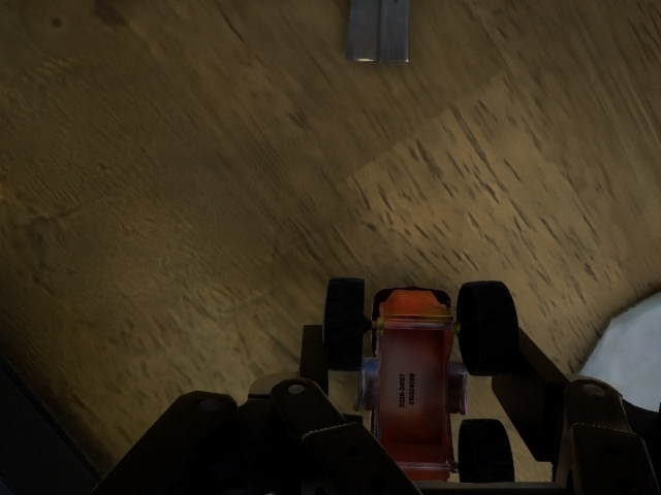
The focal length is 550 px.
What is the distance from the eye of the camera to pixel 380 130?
0.183m

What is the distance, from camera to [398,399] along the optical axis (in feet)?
0.574

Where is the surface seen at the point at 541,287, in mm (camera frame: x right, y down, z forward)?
(77, 15, 200)

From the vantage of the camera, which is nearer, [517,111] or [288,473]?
[288,473]

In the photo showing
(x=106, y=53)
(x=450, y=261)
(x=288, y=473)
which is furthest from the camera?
(x=450, y=261)

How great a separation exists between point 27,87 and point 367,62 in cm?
11.0

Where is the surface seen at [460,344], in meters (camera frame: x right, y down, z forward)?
(0.040, 0.030, 0.169)

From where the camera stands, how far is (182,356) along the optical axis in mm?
201

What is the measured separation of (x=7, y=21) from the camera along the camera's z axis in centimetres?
17.1

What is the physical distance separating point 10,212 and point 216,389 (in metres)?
0.094

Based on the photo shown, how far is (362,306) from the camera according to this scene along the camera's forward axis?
0.487ft

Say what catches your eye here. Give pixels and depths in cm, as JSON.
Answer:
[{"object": "toy car", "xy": [415, 383], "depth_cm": 17.5}]

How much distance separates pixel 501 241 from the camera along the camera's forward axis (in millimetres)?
195

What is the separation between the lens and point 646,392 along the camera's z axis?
0.684 ft

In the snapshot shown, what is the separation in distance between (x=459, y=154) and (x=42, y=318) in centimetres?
15.8

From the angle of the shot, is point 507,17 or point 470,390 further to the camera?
point 470,390

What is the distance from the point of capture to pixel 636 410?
0.125 meters

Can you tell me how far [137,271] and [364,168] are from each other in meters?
0.087
